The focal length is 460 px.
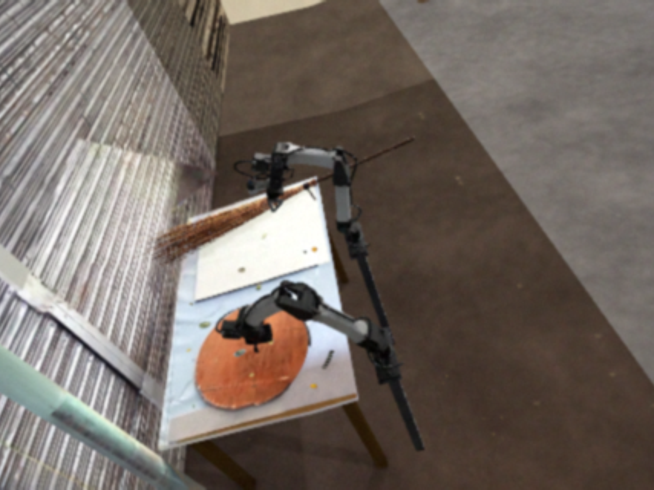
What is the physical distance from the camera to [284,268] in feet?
6.780

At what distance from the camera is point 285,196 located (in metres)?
2.389

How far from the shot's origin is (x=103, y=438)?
137.2 centimetres

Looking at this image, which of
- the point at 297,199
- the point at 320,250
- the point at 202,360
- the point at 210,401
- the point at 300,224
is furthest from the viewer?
the point at 297,199

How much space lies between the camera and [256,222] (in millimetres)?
2361

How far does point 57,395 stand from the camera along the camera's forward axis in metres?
1.231

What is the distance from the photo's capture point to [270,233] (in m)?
2.268

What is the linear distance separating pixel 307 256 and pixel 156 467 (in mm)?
1016

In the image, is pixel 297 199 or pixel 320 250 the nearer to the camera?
pixel 320 250

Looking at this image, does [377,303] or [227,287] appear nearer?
[227,287]

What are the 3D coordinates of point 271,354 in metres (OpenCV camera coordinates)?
(-0.215, 0.424, 1.763)

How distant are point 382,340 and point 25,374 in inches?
41.21

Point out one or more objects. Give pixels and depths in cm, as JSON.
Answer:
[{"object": "cream-white board", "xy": [273, 258], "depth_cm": 213.7}]

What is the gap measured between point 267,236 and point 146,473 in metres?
1.138

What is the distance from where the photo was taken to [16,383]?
112.8 cm

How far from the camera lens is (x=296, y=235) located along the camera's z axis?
7.228ft

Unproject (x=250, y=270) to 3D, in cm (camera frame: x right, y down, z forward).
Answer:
(-35.9, 11.8, 212.4)

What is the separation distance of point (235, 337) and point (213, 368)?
278mm
